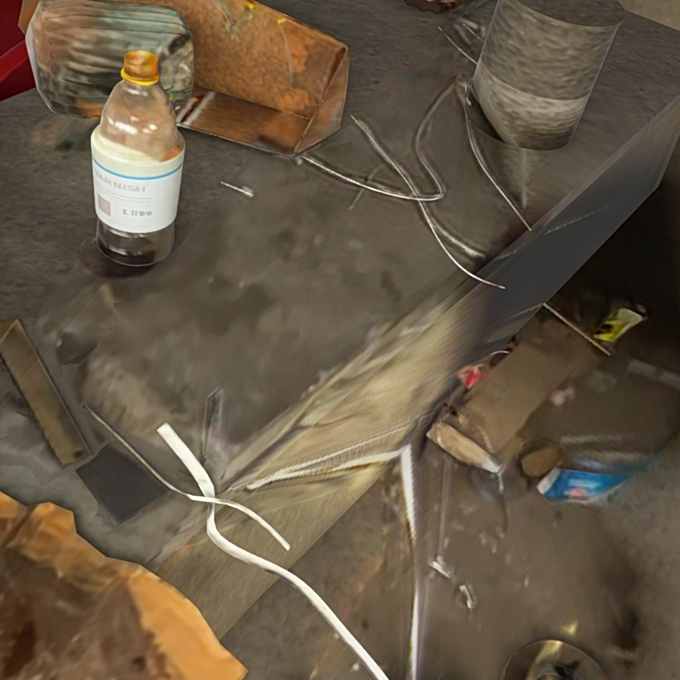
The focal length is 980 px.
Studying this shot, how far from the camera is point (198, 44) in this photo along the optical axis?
4.476 ft

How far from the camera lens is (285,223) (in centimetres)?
119.3

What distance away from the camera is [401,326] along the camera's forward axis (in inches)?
42.76

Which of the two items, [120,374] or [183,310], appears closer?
[120,374]

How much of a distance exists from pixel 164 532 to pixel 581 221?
982 mm

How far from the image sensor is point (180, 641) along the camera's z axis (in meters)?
0.784

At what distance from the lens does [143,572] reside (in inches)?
31.02

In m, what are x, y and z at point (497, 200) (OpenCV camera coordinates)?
(0.211, -0.187, 1.320)

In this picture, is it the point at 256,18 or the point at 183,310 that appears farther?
the point at 256,18

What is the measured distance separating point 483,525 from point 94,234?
60.1 centimetres

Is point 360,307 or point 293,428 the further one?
point 360,307

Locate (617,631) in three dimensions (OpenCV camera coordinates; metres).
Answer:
(0.330, 0.347, 1.170)

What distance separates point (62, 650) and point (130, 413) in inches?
9.87

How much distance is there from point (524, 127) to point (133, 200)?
63.8cm

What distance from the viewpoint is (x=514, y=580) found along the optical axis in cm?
120.2

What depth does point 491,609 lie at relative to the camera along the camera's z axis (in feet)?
3.821

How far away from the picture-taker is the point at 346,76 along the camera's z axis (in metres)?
1.309
